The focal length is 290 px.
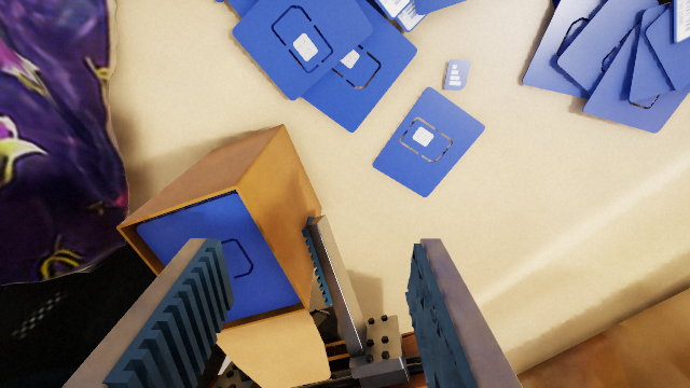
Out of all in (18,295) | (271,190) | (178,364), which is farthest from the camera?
(18,295)

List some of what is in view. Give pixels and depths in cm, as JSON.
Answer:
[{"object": "blue sim card", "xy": [460, 134], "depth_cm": 17.1}, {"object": "small brown cardboard box", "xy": [273, 363], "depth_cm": 13.7}]

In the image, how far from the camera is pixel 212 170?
126mm

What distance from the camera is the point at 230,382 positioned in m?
0.160

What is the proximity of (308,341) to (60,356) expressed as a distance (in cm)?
17.9

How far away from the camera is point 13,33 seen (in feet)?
0.415

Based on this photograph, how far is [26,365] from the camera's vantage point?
17.8cm

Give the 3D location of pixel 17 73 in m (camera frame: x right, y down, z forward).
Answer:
(-0.160, -0.059, 0.143)

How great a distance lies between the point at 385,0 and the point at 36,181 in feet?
0.638

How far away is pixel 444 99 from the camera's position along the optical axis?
162 mm

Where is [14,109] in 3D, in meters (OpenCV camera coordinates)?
(-0.163, -0.042, 0.144)

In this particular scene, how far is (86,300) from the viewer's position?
0.691ft

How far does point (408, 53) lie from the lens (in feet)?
0.491

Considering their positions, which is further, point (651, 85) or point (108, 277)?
point (108, 277)

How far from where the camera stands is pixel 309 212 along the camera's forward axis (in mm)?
165

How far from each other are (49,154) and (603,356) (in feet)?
1.317

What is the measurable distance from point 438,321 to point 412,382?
10.0cm

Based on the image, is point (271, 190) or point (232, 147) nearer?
point (271, 190)
